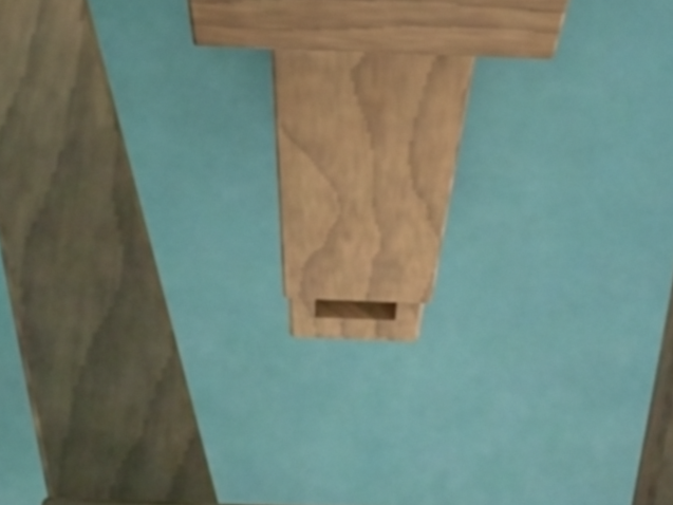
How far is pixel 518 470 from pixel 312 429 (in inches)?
2.71

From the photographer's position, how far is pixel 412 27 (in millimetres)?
138

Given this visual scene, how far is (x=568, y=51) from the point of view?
20.4 cm

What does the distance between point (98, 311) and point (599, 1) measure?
11.1 cm

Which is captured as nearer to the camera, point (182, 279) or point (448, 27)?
point (448, 27)

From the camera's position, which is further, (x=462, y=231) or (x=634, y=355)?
(x=634, y=355)

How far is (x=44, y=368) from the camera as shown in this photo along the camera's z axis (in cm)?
11.2

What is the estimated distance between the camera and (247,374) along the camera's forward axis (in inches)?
12.56

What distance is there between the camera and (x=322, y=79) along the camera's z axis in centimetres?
14.8

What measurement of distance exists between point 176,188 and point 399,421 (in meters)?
0.126

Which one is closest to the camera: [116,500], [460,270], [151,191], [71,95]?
[116,500]

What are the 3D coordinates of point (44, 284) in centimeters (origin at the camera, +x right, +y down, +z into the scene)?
(-2.8, 0.3, 11.6)

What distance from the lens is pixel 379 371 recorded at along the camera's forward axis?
0.314m

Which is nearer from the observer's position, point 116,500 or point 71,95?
point 116,500

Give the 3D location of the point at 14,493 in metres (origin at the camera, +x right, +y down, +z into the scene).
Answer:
(-0.109, 0.082, 0.409)

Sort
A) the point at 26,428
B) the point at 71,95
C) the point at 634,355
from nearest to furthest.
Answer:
the point at 71,95
the point at 634,355
the point at 26,428

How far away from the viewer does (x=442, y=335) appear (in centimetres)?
29.5

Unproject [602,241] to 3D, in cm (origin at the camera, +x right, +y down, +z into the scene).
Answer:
(5.6, -0.2, 25.5)

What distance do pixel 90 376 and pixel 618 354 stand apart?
0.692 feet

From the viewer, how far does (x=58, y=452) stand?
0.108 metres

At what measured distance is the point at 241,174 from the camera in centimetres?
23.9

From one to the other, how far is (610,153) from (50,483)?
149 millimetres

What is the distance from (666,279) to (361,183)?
123mm
